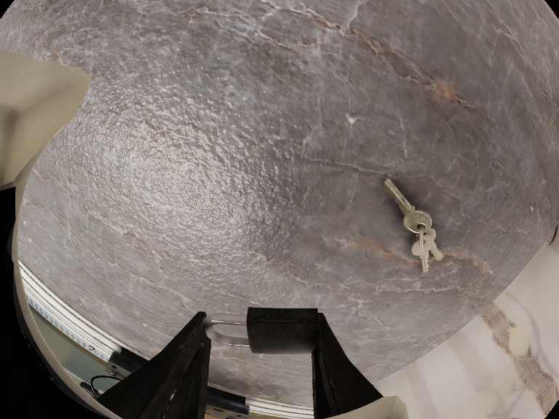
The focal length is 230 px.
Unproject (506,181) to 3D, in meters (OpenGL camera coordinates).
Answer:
(0.168, 0.021, -0.112)

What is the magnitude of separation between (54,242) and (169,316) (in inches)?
4.91

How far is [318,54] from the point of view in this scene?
3.43 inches

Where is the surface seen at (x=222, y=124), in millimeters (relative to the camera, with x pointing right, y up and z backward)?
(-27, 40, -102)

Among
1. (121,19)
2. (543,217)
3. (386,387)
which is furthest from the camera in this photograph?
(386,387)

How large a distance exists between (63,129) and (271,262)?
16.1 centimetres

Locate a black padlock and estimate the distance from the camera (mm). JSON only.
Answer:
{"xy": [296, 334], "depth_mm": 84}

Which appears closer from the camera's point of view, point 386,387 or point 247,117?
point 247,117

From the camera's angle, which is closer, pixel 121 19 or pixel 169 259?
pixel 121 19

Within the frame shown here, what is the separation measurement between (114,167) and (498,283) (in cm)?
35.3

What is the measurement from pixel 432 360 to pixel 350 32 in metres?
0.44

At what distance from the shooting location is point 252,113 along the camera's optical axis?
10.0 cm

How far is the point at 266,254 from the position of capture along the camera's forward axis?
0.14 metres

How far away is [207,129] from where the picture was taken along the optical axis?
4.03 inches

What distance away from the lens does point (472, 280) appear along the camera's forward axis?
0.511ft

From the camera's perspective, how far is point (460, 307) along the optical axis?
173 millimetres

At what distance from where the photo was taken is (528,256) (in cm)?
15.0

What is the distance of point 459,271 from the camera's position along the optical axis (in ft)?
0.49
